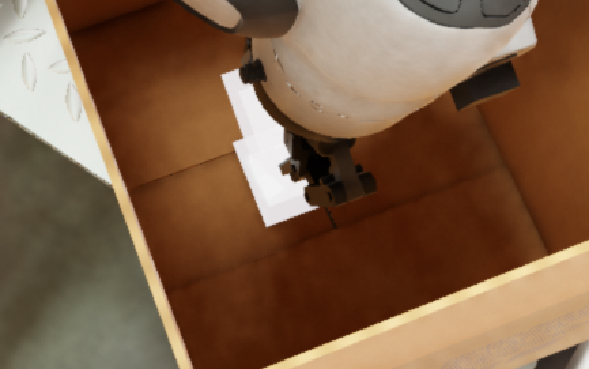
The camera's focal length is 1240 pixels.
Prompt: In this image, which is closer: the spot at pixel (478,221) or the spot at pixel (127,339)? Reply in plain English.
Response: The spot at pixel (478,221) is the nearer one.

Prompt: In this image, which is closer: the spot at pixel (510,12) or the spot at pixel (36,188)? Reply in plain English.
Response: The spot at pixel (510,12) is the nearer one.

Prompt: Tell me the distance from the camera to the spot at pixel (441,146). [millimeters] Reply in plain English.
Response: I'd estimate 893 millimetres.

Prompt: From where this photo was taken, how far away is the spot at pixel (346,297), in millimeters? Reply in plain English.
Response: Roughly 856 millimetres from the viewpoint.

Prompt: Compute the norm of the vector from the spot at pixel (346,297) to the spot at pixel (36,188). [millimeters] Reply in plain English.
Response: Roughly 602 millimetres.

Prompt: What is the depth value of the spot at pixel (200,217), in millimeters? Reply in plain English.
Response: 872 millimetres.

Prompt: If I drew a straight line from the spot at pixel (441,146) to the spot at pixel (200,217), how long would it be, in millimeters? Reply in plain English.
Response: Looks like 179 millimetres.

